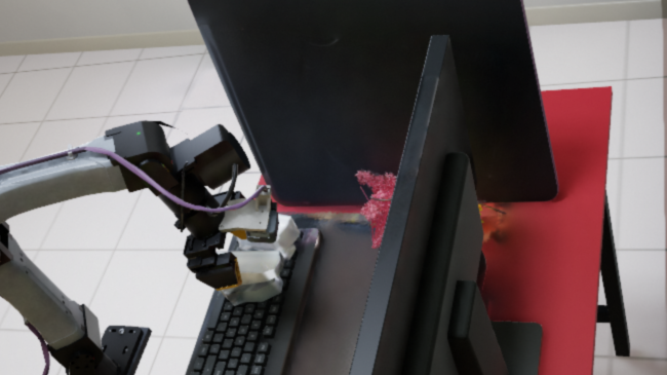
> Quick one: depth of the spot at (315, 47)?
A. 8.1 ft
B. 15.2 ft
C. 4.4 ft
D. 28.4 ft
C
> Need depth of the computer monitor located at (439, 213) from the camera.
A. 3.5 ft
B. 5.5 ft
A
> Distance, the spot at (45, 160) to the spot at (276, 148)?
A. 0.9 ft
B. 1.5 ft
B
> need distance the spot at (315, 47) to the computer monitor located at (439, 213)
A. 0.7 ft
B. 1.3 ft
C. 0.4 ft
B
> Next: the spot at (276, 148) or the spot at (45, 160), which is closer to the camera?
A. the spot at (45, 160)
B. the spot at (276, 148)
A
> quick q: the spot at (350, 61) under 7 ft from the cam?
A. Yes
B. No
A
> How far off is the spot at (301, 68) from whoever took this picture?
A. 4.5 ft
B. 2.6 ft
A
